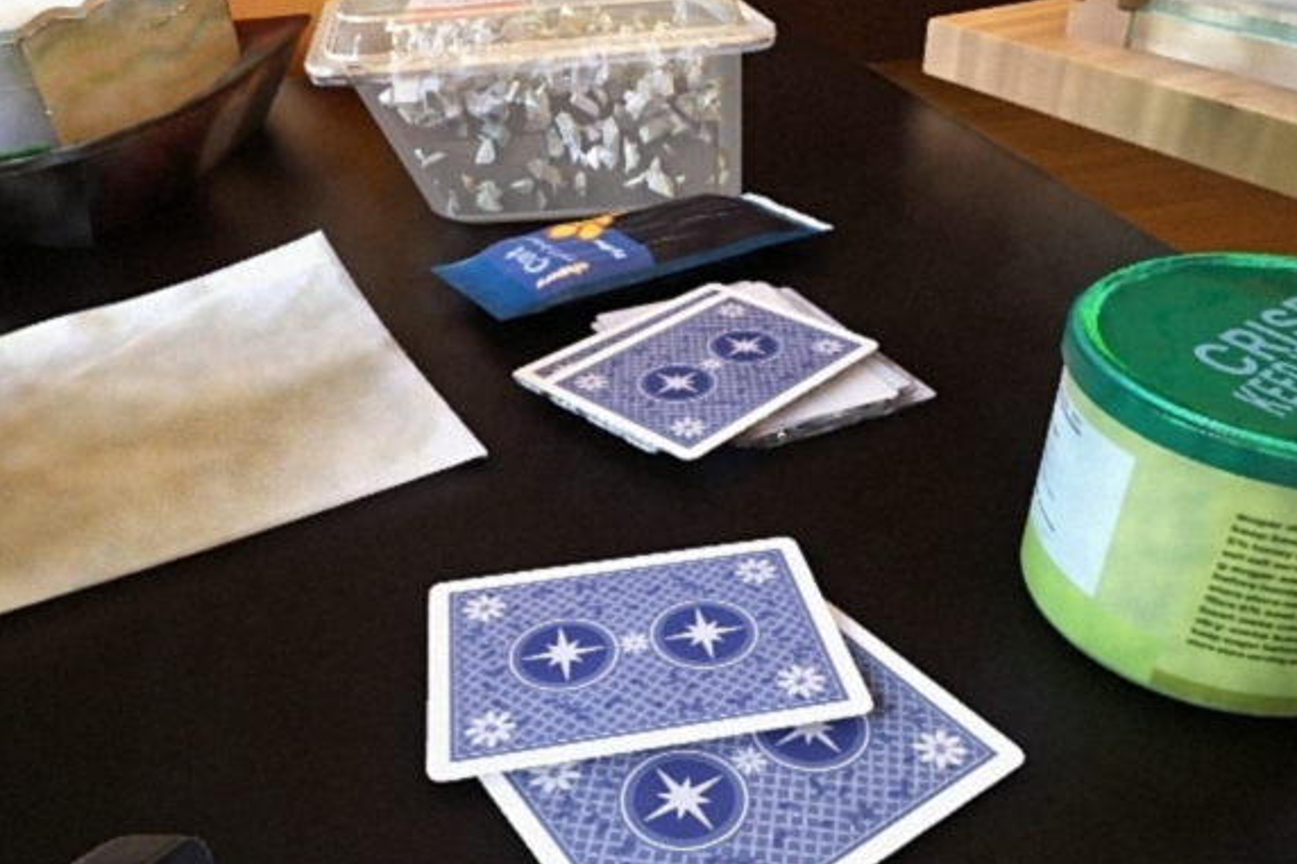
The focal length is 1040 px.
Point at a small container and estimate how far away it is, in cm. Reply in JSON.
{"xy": [1125, 518], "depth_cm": 20.0}
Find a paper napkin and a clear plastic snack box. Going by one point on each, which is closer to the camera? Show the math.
Paper napkin: at (302, 386), depth ≈ 31.3 cm
Clear plastic snack box: at (577, 37), depth ≈ 39.6 cm
Compare the depths: 31.3 < 39.6
Closer: paper napkin
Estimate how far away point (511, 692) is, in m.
0.215
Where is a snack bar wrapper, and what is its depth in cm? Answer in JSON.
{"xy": [515, 277], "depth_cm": 35.2}
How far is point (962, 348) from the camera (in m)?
0.336
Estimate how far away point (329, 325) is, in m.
0.333
